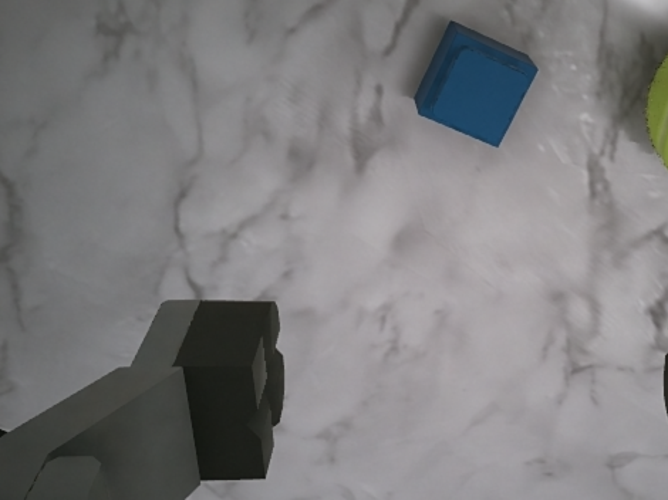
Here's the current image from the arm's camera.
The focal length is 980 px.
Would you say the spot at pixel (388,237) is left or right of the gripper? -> Left
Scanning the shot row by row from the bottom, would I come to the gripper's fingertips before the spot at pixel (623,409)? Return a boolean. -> False
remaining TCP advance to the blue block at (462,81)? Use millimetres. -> 202 millimetres
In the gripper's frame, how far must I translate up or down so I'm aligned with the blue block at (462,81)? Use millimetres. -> 35 millimetres down
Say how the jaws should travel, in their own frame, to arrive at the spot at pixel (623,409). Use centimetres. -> 7.1 centimetres to the right; 19.4 centimetres down; 22.5 centimetres forward
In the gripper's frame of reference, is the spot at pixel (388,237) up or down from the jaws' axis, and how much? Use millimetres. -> 105 millimetres down
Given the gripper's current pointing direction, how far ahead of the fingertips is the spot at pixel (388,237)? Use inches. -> 8.6 inches
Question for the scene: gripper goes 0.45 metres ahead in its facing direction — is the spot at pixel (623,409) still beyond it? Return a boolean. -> False
